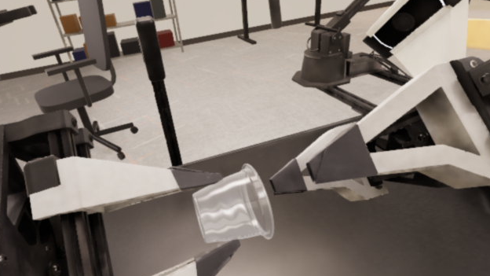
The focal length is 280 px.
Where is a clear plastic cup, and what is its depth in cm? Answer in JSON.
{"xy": [225, 207], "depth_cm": 14.4}
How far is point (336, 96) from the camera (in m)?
0.683
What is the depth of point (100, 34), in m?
1.713
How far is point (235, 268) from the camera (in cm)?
33.4
